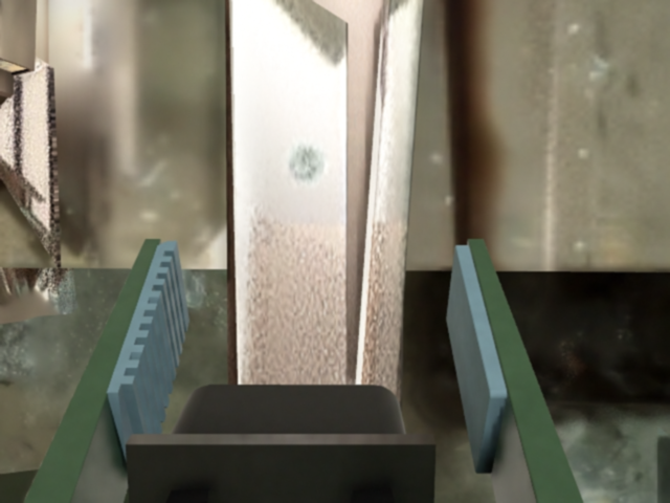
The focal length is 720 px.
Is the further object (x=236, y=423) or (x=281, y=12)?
(x=281, y=12)

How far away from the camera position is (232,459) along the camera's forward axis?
0.063m

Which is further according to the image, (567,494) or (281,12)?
(281,12)

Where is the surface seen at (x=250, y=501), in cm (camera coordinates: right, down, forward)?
(-0.7, 2.2, 6.4)

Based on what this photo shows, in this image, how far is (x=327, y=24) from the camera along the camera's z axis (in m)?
0.181

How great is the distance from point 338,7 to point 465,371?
11.1 cm

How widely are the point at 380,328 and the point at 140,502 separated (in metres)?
0.130

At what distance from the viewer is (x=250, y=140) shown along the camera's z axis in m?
0.180

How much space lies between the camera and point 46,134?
0.713 ft

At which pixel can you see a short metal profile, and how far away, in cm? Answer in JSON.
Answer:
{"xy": [272, 116], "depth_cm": 18.1}

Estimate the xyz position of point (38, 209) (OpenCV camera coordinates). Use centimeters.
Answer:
(-9.0, -1.3, 21.9)

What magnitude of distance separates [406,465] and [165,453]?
0.021 meters

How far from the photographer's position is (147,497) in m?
0.063

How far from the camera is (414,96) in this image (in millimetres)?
187

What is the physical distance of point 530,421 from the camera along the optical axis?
0.119m

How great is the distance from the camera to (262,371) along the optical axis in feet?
0.604

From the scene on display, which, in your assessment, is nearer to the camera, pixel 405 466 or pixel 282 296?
pixel 405 466
